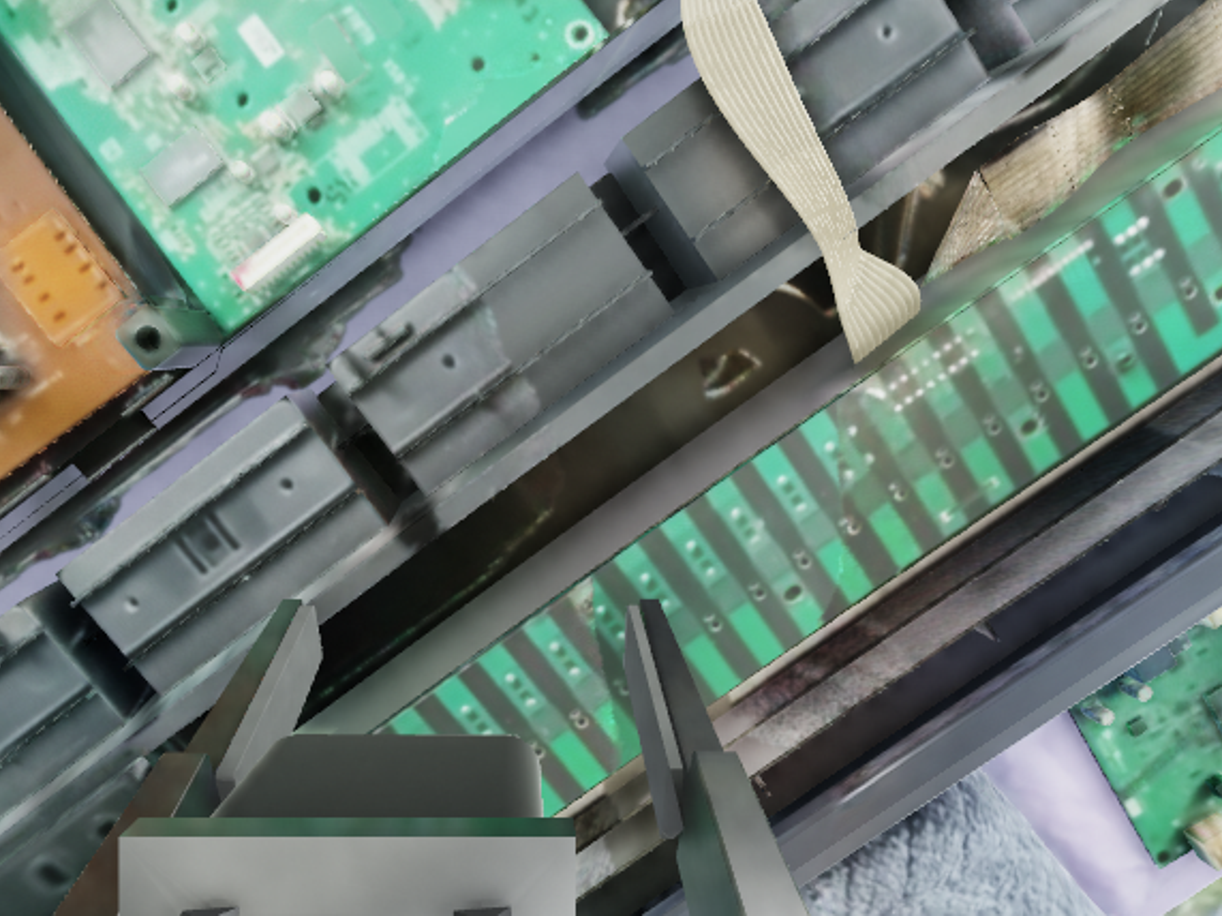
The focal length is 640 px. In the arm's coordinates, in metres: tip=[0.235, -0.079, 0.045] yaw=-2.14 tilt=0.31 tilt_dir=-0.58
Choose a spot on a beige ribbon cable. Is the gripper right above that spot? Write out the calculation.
Beige ribbon cable: at (767, 93)
Where the gripper would land: (487, 541)
Gap right in the image: about 0.066 m
Gap up in the image: about 0.117 m
Image right, in the arm's axes = (cos(yaw), sin(yaw)) = (cos(-2.14), sin(-2.14)) = (-0.539, -0.842)
Image up, in the arm's axes = (-sin(yaw), cos(yaw)) = (0.842, -0.539)
Move = gap right * image right + gap up * image up = 0.066 * (-0.539, -0.842) + 0.117 * (0.842, -0.539) = (0.063, -0.119) m
Target = tip + move = (0.235, -0.079) + (0.063, -0.119) = (0.298, -0.198) m
Distance to move = sqrt(0.063^2 + (-0.119)^2) = 0.135 m
Lined up (within 0.02 m)? 0.135 >= 0.02, so no
